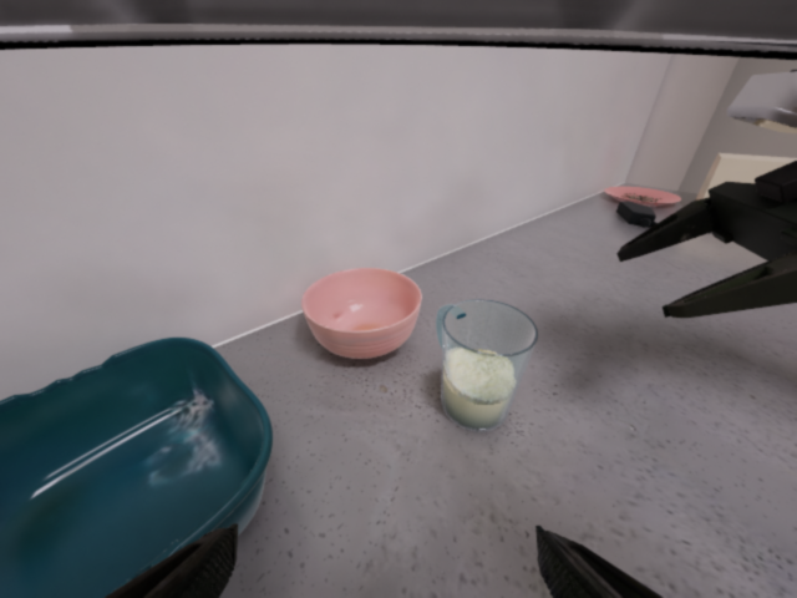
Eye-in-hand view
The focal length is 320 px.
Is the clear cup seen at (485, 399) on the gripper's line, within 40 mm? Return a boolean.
false
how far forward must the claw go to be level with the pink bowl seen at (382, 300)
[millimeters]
The pink bowl seen at (382, 300) is 357 mm ahead.
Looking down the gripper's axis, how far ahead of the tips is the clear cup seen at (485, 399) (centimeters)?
18.6 cm.
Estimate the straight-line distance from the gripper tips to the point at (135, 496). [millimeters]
That's about 282 mm.
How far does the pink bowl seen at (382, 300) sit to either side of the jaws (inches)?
My estimate is 0.8 in left.
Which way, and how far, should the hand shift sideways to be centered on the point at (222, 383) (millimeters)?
I'd say 164 mm left.
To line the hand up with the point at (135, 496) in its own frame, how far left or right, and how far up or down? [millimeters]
The alignment correction needed for the point at (135, 496) in the gripper frame is 212 mm left and 63 mm down.
